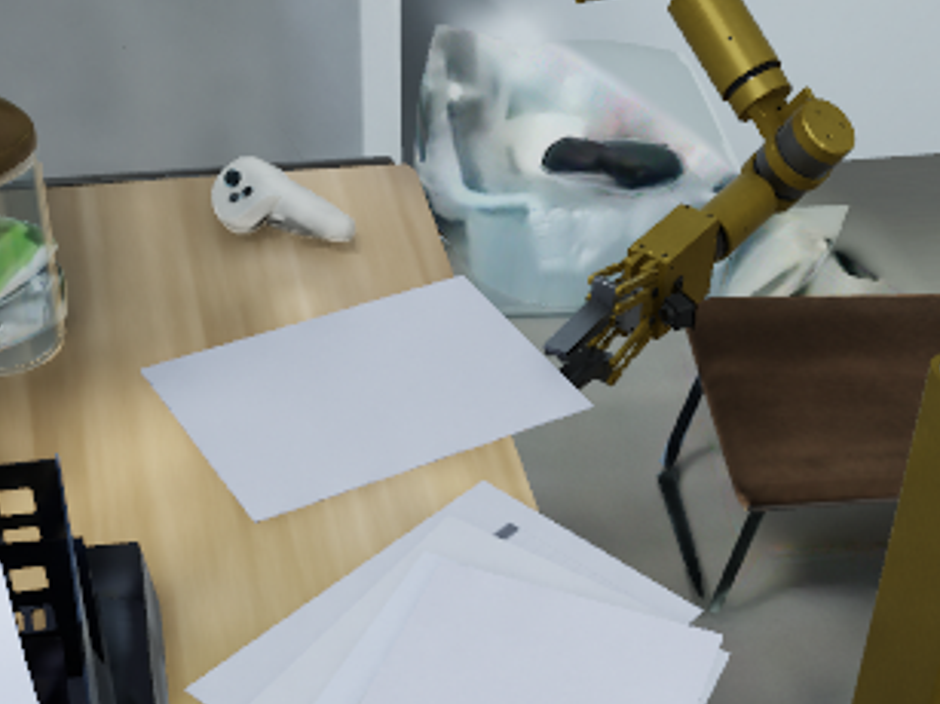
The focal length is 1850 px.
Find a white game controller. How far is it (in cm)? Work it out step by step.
Pixel: (243, 209)
Opposite edges: (211, 191), (330, 202)
Apparent span = √((330 − 211)² + (202 − 191)²) = 120 px
Physical span ≈ 10.9 cm
Depth = focal length × physical span ÷ apparent span = 1850 × 10.9 ÷ 120 = 168.0 cm
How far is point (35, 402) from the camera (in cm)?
144.2
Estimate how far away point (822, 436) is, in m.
2.30
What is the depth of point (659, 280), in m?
1.60
